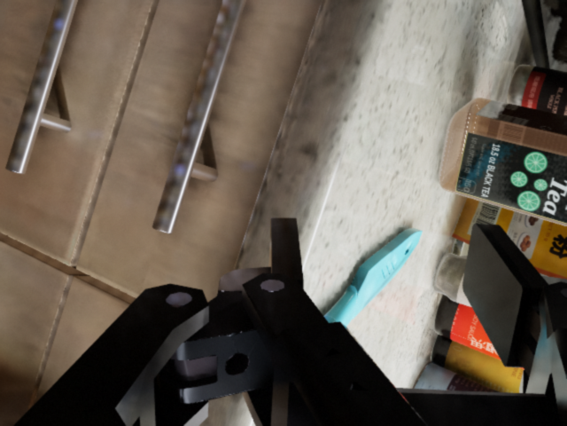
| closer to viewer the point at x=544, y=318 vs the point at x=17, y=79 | point at x=544, y=318 |
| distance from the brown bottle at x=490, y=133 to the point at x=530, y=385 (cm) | 32 |
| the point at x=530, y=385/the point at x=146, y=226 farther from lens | point at x=146, y=226 |
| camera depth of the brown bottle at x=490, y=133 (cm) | 42 |
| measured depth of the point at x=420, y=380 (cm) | 62 |
